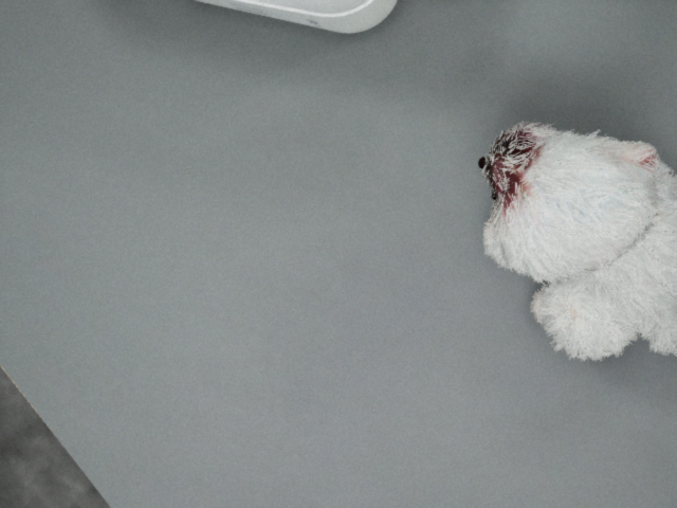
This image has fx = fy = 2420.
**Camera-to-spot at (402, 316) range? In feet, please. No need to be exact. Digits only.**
5

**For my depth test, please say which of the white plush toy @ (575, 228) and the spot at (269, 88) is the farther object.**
spot at (269, 88)

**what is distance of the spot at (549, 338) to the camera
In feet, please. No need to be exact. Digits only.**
5

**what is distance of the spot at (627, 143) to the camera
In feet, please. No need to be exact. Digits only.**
5

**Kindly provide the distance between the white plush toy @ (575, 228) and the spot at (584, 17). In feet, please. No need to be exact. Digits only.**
1

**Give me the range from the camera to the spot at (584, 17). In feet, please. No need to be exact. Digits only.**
5

